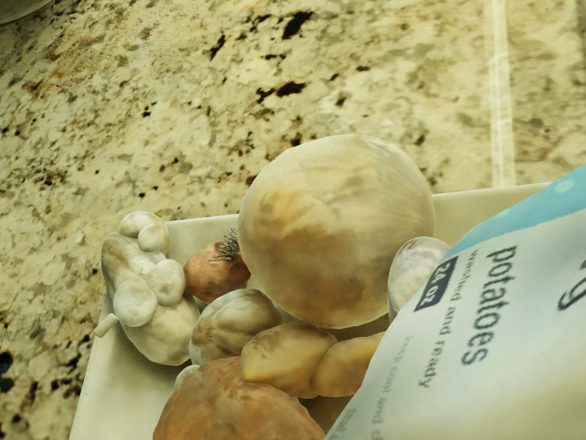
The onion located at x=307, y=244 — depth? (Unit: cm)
25.7
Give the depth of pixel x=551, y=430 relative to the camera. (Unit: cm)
14.0
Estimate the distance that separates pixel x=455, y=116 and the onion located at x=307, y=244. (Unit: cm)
17.6
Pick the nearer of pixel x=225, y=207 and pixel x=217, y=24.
pixel x=225, y=207
